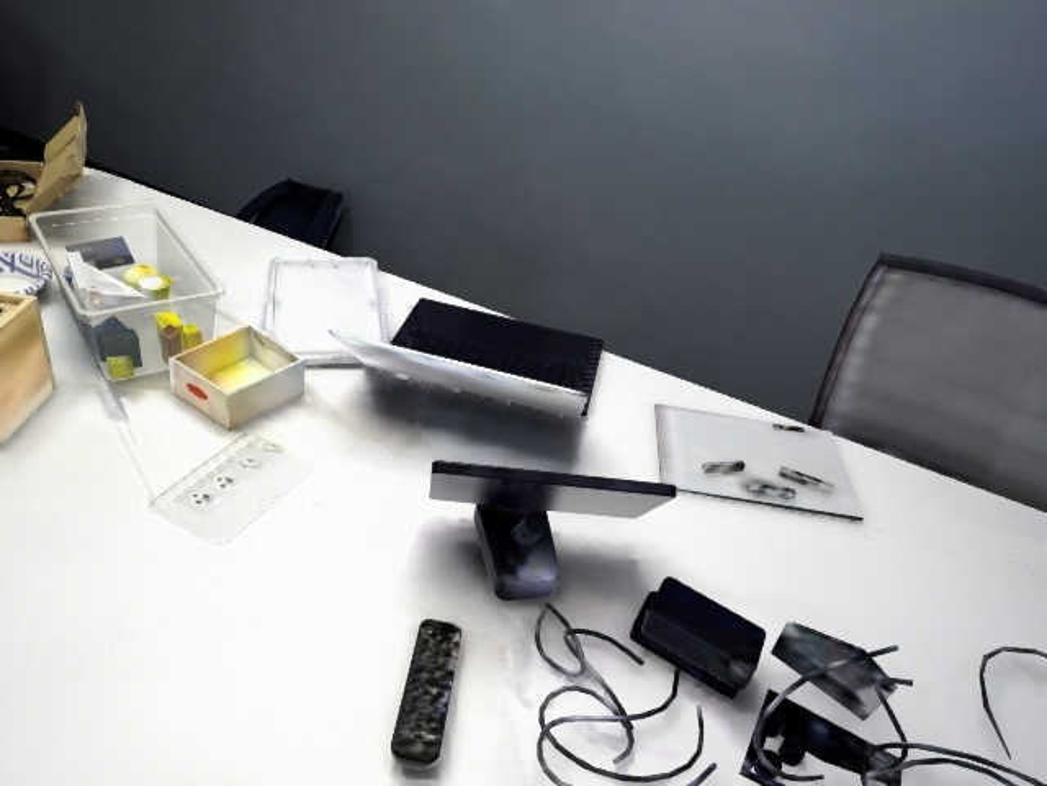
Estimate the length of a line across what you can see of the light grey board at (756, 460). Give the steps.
Real size ≈ 29.2 cm
Endpoints: (657, 444), (848, 476)
Size in pixels = √((848 - 657)² + (476 - 444)²) = 194 px
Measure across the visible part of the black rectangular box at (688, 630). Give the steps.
Real size ≈ 14.7 cm
Endpoints: (643, 605), (756, 669)
Size in pixels = √((756 - 643)² + (669 - 605)²) = 130 px
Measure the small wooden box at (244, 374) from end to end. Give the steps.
Real size ≈ 16.0 cm
Endpoints: (184, 401), (294, 352)
Size in pixels = √((294 - 184)² + (401 - 352)²) = 120 px
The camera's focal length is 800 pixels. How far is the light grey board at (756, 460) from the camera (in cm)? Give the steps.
Depth = focal length · real size / size in pixels = 800 · 29.2 / 194 = 120.4 cm
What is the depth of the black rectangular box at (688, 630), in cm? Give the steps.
Depth = focal length · real size / size in pixels = 800 · 14.7 / 130 = 90.5 cm
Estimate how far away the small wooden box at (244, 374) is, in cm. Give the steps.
Depth = focal length · real size / size in pixels = 800 · 16.0 / 120 = 106.7 cm
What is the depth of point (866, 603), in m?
1.01
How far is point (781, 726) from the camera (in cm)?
82.4
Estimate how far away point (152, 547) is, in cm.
90.4
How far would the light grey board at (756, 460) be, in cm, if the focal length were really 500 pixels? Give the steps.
Depth = focal length · real size / size in pixels = 500 · 29.2 / 194 = 75.3 cm
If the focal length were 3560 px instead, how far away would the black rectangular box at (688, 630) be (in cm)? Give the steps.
Depth = focal length · real size / size in pixels = 3560 · 14.7 / 130 = 402.6 cm
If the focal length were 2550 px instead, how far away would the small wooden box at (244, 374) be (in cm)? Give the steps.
Depth = focal length · real size / size in pixels = 2550 · 16.0 / 120 = 340.0 cm
